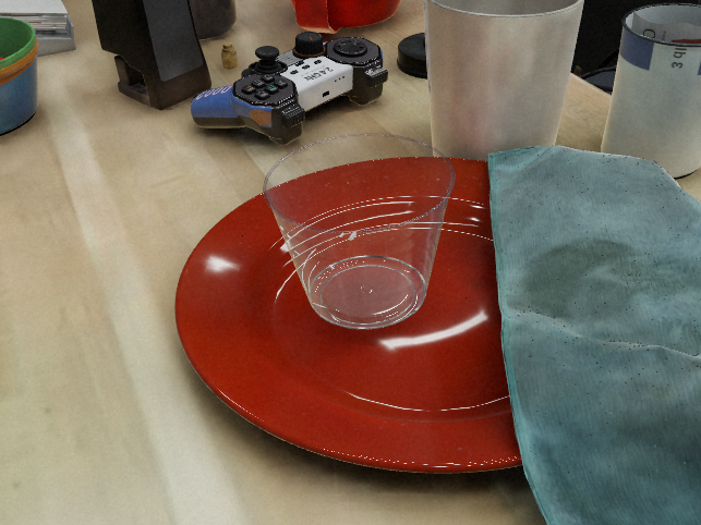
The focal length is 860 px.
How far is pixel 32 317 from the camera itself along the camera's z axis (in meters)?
0.471

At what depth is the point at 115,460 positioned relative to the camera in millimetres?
386

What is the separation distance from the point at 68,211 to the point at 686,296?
0.379 meters

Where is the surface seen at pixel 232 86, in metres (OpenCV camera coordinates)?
(-0.087, -0.130, 0.623)

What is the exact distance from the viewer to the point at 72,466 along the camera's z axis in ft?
1.259

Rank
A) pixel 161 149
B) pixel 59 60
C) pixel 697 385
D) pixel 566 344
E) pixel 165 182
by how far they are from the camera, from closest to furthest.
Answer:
pixel 697 385 → pixel 566 344 → pixel 165 182 → pixel 161 149 → pixel 59 60

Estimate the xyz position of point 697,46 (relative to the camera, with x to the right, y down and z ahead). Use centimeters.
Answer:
(20.3, -12.7, 50.8)

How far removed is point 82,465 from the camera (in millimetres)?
384

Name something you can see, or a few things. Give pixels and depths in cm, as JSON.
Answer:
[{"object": "green bowl", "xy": [12, 47], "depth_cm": 69.6}, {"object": "black speaker", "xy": [166, 45], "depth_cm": 66.3}, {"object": "small clear cup", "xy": [325, 217], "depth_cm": 46.1}]

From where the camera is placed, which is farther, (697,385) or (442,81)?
(442,81)

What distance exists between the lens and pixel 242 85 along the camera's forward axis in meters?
0.618

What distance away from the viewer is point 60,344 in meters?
0.452

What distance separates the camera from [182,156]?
61.9 cm

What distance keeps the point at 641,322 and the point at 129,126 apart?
1.393ft

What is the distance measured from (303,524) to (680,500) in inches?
5.80

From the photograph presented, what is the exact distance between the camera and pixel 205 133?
0.648 m

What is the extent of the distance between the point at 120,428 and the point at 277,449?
7.6cm

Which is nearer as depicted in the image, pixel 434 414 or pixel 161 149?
pixel 434 414
